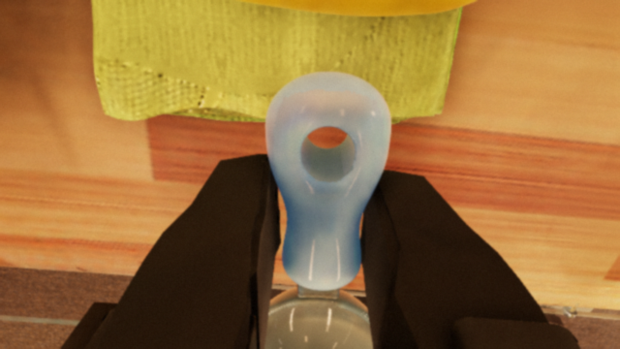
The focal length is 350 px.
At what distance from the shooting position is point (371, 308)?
64 millimetres

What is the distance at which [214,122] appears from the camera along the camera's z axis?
0.372ft

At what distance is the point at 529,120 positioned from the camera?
11.3cm

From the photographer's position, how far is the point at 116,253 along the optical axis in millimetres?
139

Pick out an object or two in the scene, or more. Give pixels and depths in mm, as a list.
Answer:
- scoop [322,226]: 65 mm

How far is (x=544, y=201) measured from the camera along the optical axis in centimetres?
12.8

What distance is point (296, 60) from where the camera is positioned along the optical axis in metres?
0.098

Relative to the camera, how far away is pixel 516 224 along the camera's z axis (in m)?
0.133

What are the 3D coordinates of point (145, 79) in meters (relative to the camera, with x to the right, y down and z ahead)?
(-0.045, -0.026, 0.096)

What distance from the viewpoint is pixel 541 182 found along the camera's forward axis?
0.124 m

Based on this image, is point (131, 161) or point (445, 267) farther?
point (131, 161)

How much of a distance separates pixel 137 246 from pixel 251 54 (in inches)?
3.56

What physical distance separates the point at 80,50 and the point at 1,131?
0.139 ft

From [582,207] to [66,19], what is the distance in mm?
182

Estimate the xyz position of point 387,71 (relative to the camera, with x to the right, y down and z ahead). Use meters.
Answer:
(0.022, -0.029, 0.098)

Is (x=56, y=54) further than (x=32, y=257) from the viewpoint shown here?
No

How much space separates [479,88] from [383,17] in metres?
0.040

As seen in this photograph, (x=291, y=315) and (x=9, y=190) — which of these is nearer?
(x=291, y=315)
